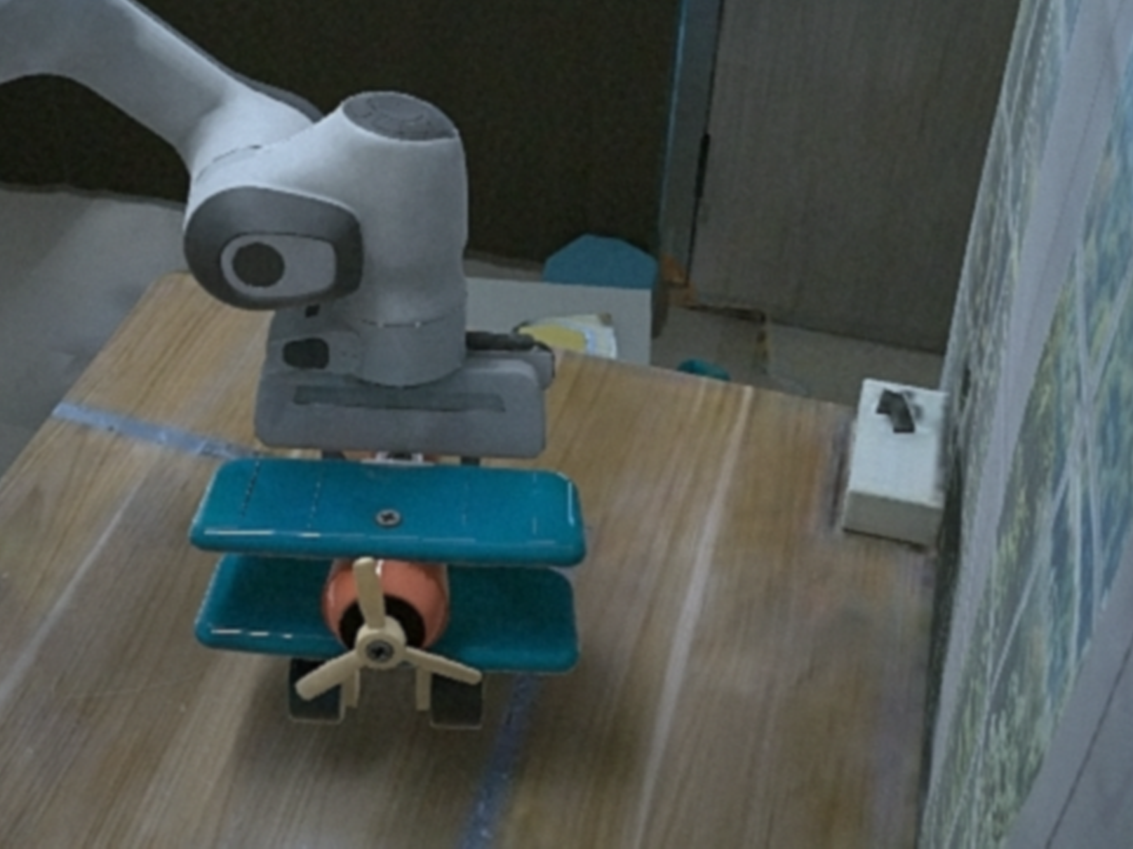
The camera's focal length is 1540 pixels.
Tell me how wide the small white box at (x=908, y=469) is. I'd put it at 7 cm.
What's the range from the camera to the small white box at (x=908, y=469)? 121 cm from the camera.
